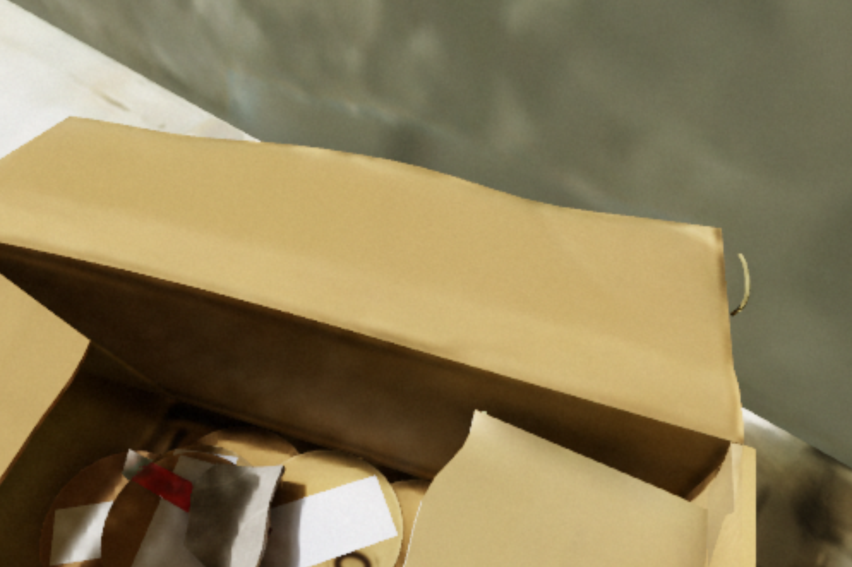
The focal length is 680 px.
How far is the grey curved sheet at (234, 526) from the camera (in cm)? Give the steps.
True span ~ 2.8 cm
Opposite edges: (188, 514), (267, 535)
Apparent span = sqrt((267 - 188)**2 + (535 - 514)**2) = 82 px
Depth = focal length * true span / apparent span = 680 * 2.8 / 82 = 23.2 cm
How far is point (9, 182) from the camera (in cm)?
22.6
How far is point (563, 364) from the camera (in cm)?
17.1
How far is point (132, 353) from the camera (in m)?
0.248
